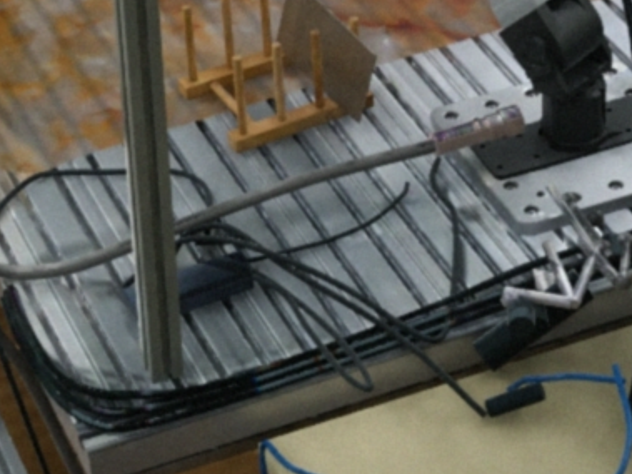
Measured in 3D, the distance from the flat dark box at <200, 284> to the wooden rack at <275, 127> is 0.27 meters.
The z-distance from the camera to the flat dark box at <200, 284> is 2.12 meters.
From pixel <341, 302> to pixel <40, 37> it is 0.61 meters.
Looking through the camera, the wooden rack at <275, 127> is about 2.33 meters away.
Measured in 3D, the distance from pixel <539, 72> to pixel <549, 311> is 0.27 meters.
